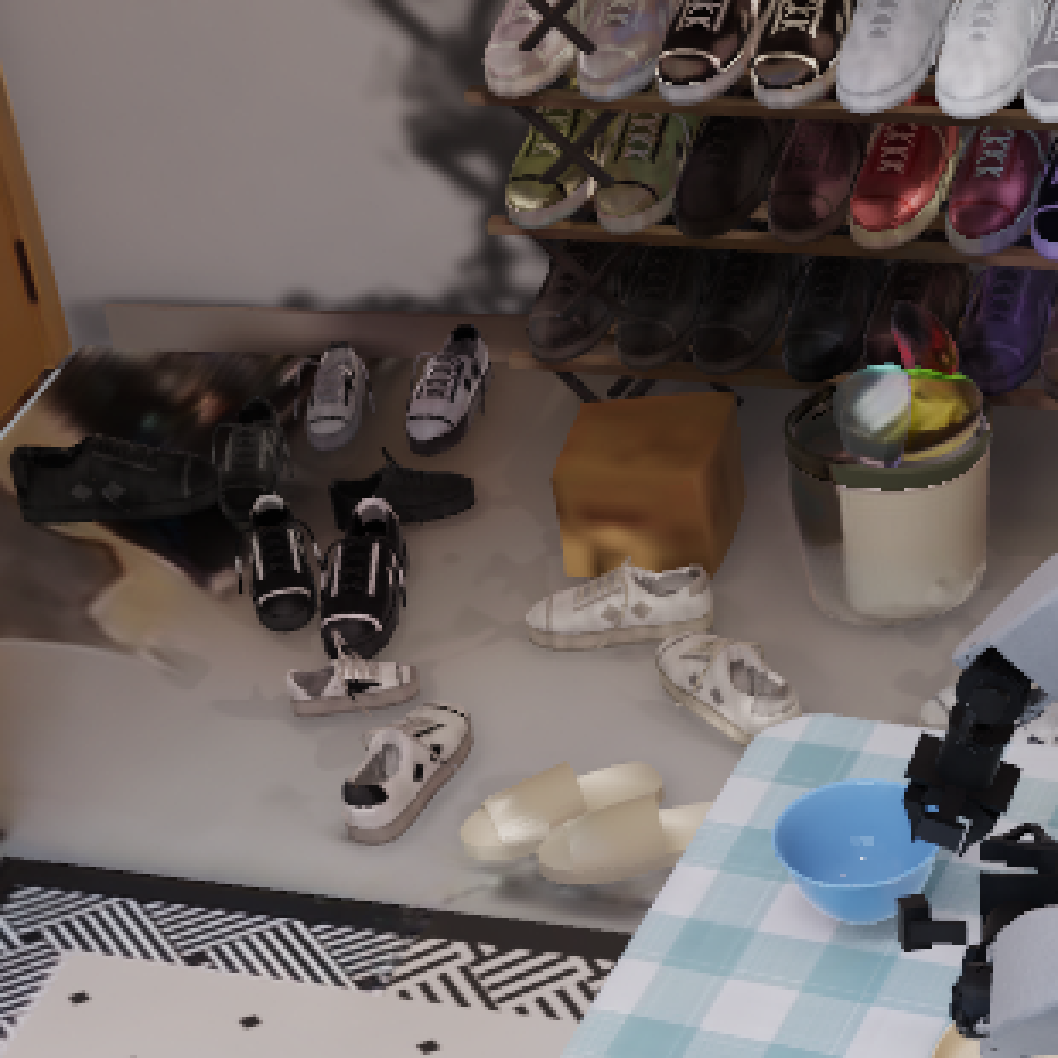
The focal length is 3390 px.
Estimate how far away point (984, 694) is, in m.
3.098
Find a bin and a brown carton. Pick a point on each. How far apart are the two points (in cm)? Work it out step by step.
Bin: at (906, 517), depth ≈ 434.1 cm
Brown carton: at (636, 499), depth ≈ 455.8 cm
Difference in the image plane ≈ 33.9 cm
Depth difference = 455.8 − 434.1 = 21.7 cm
Total distance = √(difference in the image plane² + depth difference²) = √(33.9² + 21.7²) = 40.3 cm
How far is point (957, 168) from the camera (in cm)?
444.8
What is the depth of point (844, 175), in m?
4.460
